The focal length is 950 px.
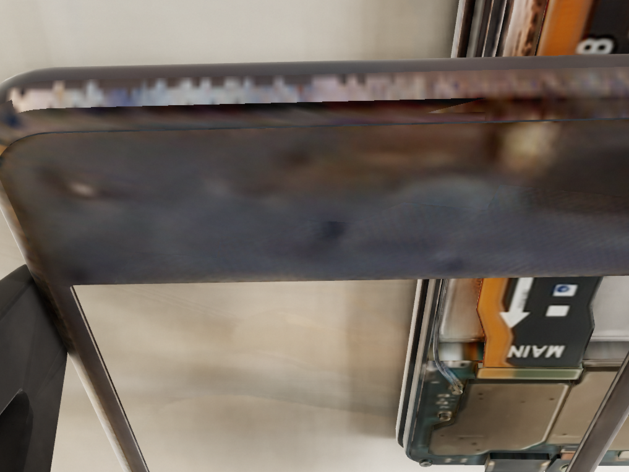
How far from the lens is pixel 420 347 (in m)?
0.17

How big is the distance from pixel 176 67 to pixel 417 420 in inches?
4.83

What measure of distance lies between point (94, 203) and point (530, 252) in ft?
0.14

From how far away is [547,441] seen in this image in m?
0.19

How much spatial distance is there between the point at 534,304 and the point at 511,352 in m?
0.02

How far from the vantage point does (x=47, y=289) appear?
102 millimetres

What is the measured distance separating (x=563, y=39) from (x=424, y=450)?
11.6 cm

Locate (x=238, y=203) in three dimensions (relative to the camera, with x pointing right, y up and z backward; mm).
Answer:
(-7, 3, -90)

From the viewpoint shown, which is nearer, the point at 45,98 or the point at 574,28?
the point at 45,98

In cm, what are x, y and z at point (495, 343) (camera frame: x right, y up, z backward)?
(3.1, -1.8, -16.2)

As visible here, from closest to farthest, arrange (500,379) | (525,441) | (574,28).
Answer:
(574,28)
(500,379)
(525,441)

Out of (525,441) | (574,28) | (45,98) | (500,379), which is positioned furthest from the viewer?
(525,441)

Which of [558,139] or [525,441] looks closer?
[558,139]

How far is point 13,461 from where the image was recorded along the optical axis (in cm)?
10.0

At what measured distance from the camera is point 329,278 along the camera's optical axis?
0.10 metres

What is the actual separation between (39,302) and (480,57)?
0.181 ft

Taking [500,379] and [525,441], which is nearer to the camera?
[500,379]

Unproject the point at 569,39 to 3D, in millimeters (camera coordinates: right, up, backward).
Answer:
(29, 22, -106)

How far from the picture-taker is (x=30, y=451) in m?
0.10

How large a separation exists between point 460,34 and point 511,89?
34mm

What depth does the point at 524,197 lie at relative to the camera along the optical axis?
0.295ft

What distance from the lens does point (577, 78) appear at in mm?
81

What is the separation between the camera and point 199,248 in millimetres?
96
